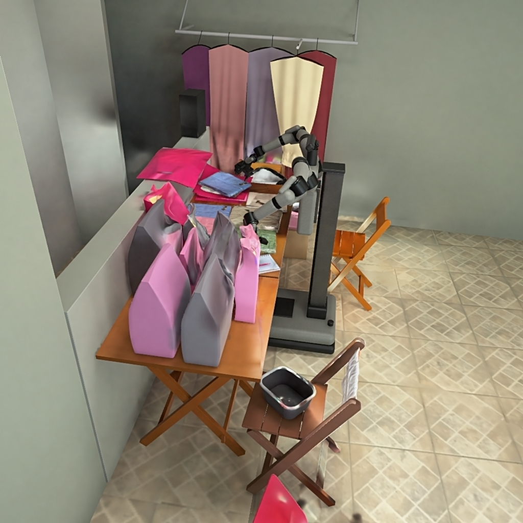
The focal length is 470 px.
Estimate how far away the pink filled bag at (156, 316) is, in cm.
196.6
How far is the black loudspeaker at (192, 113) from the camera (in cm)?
328.0
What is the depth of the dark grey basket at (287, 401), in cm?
208.9
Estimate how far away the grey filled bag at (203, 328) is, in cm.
192.3
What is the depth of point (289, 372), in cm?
218.2
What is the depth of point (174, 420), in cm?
229.3
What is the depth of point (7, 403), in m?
1.405
